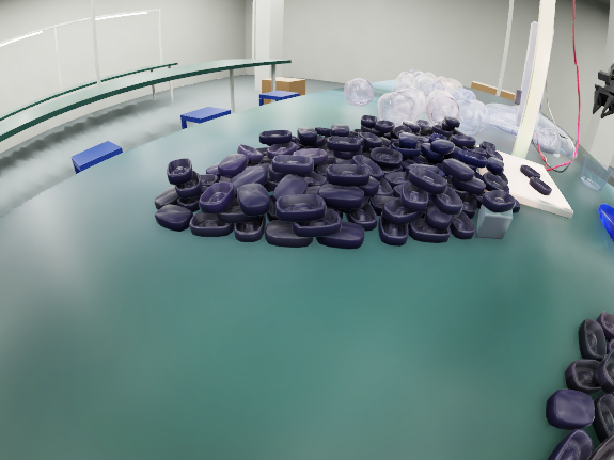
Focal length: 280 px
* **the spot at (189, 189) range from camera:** 29.8 centimeters.
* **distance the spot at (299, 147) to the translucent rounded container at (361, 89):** 45.8 centimeters.
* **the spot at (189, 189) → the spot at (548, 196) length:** 56.0 centimeters.
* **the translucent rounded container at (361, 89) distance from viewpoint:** 77.8 centimeters.
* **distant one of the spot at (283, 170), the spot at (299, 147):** The spot at (299, 147).
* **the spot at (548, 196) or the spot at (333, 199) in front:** The spot at (333, 199).
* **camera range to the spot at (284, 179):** 32.0 centimeters.
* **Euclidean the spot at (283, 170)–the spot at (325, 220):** 8.0 centimeters.
